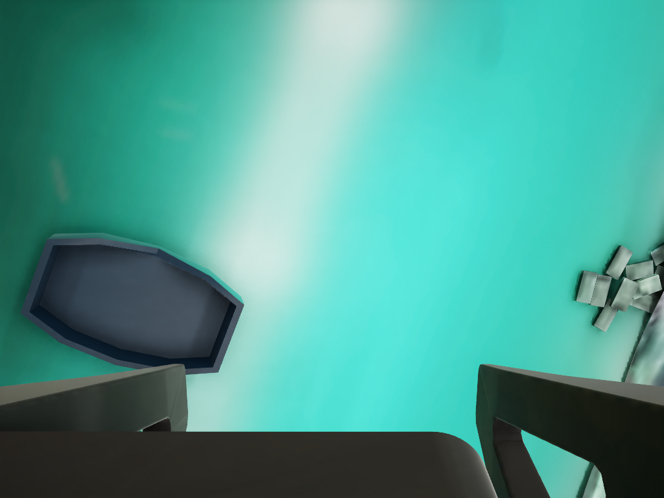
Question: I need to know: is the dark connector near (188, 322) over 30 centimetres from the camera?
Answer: No

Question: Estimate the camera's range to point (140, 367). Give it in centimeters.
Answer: 16.5

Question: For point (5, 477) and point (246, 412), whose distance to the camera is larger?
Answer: point (246, 412)

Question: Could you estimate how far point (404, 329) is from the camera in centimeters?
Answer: 20.6

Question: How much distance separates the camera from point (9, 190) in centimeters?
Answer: 17.3

